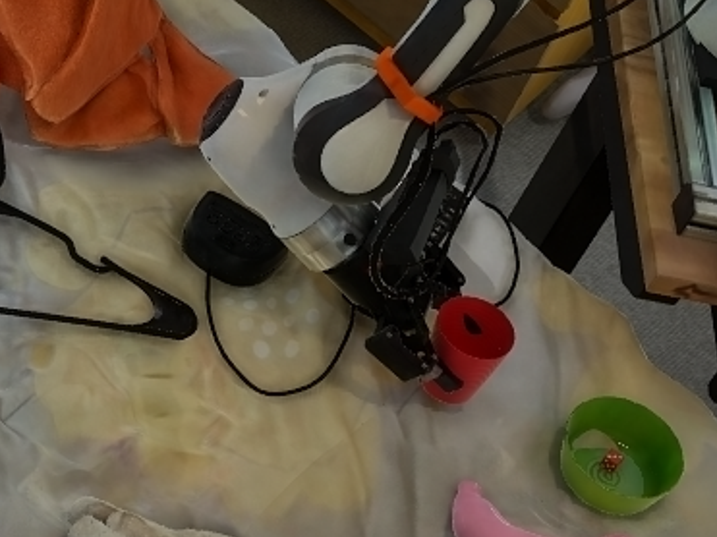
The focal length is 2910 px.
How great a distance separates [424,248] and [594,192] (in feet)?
1.488

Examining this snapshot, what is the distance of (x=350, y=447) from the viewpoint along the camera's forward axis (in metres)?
2.698

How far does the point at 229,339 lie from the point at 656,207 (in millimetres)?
467

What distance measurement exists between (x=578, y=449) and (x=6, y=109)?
657 millimetres

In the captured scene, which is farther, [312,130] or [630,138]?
[630,138]

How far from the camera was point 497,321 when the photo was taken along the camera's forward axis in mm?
2734

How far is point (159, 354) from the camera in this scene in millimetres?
2711

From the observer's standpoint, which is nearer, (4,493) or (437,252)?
(4,493)

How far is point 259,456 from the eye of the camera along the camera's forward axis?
2.663 metres

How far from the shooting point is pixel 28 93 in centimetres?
274.8

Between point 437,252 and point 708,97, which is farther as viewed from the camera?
point 708,97

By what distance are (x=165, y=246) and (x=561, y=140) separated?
23.83 inches

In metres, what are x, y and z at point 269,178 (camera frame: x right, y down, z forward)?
(-0.079, -0.080, 2.592)

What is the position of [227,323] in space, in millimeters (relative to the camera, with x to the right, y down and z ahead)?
(-124, 52, 2734)

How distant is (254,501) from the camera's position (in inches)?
103.43

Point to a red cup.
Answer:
[466, 356]

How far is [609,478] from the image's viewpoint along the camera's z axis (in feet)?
9.145

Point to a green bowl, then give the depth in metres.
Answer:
[650, 449], 2.808 metres

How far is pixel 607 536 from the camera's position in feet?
8.952
